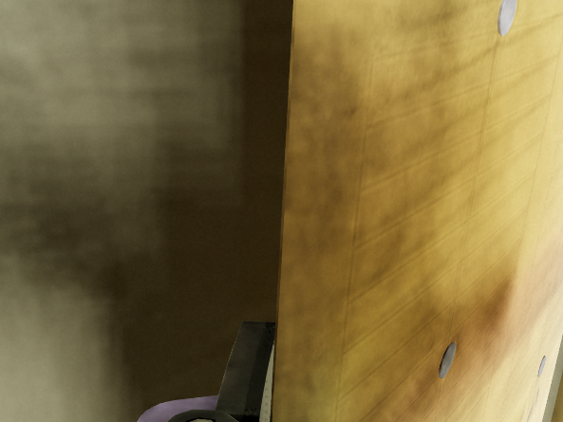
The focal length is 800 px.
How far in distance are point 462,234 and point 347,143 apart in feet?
0.197

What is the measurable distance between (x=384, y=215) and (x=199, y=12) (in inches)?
5.38

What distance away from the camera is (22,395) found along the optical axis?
0.274m

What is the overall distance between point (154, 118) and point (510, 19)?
0.132 m

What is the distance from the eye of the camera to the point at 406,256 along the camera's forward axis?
13.5cm

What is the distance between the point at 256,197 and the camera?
10.74 inches

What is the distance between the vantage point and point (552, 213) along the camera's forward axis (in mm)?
230

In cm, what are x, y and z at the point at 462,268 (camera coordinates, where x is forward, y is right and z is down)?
(16.5, 3.7, 1.2)

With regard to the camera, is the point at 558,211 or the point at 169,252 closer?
the point at 558,211

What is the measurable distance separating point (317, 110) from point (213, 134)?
6.36 inches

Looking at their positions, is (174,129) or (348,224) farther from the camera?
(174,129)

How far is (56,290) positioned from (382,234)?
0.542 feet

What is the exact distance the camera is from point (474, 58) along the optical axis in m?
0.135

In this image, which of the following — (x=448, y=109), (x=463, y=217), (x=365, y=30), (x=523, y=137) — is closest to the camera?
(x=365, y=30)

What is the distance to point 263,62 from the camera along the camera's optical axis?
253 mm

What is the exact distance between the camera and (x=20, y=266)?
25.3cm

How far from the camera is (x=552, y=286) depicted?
270mm

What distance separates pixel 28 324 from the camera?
26.3 cm

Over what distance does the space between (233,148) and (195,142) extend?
0.043 ft

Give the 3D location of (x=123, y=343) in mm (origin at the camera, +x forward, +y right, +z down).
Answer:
(279, -55, 46)

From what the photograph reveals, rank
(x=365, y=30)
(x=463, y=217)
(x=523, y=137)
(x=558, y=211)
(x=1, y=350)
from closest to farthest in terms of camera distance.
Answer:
(x=365, y=30)
(x=463, y=217)
(x=523, y=137)
(x=558, y=211)
(x=1, y=350)

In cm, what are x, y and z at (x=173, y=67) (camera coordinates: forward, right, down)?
(24.3, -3.3, -4.3)

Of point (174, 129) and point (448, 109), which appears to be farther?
point (174, 129)
